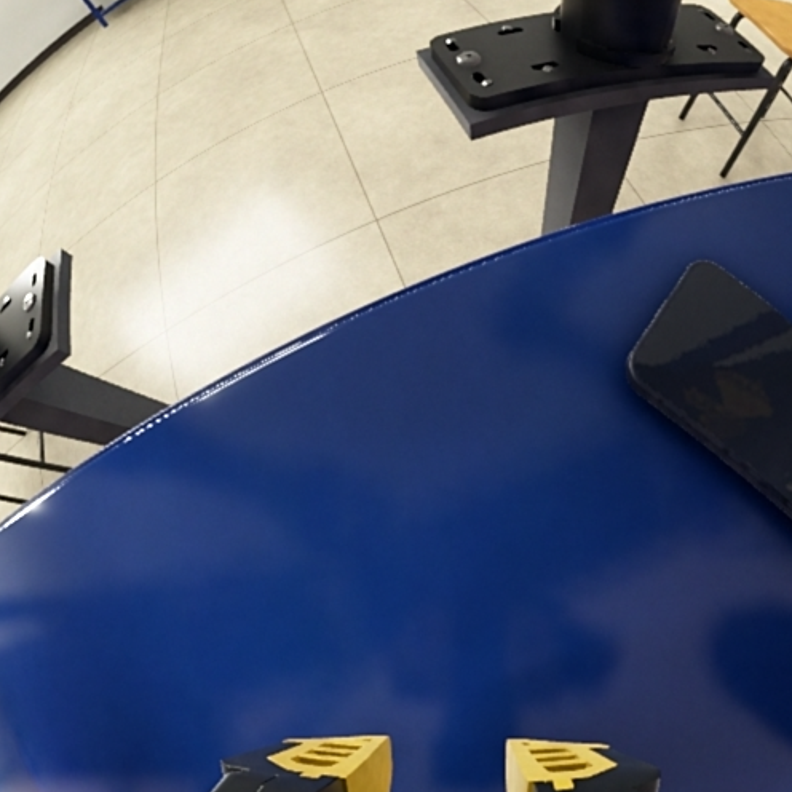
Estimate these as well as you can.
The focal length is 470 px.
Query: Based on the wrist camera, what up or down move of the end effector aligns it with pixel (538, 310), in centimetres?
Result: You need 15.9 cm up.
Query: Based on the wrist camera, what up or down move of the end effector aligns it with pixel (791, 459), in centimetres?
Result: You need 9.8 cm up.
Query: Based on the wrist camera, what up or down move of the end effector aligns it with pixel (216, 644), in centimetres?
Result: You need 2.0 cm up.
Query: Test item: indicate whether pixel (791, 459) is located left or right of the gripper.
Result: My answer: right.
